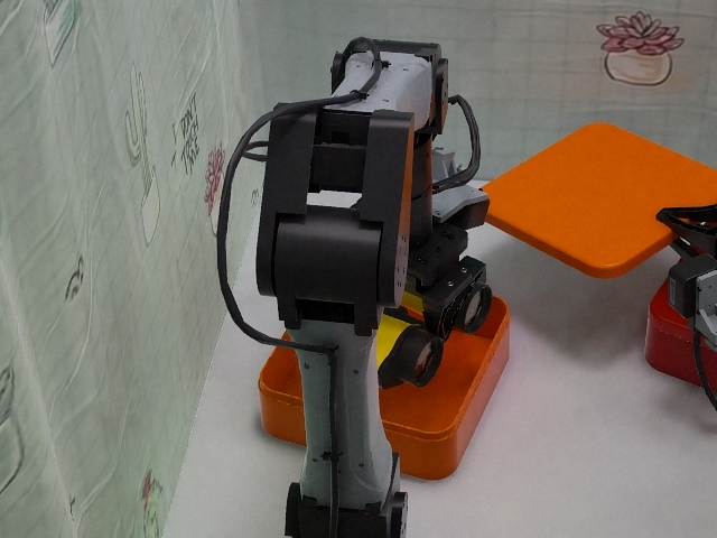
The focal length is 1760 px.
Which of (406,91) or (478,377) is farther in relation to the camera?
(478,377)

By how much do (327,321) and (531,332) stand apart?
0.508 metres

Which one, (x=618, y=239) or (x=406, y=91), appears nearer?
(x=406, y=91)

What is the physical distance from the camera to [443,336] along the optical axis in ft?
4.911

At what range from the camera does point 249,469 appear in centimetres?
151.7

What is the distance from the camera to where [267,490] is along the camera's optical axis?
58.98 inches

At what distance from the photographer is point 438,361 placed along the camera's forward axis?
1485 millimetres

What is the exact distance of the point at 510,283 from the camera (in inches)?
66.13

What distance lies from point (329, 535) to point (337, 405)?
5.37 inches

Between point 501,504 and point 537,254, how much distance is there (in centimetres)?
31.8

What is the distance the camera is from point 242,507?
58.47 inches

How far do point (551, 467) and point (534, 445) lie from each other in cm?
2.9

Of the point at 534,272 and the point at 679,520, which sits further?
the point at 534,272

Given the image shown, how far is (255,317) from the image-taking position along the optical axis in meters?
1.657

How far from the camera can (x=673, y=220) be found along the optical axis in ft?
5.044

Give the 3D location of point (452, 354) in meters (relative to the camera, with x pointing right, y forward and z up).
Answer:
(0.085, 1.607, -0.078)

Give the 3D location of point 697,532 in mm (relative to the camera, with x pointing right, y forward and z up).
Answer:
(278, 1447, -217)

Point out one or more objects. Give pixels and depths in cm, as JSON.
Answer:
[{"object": "orange case lid", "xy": [603, 233], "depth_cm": 154.0}]
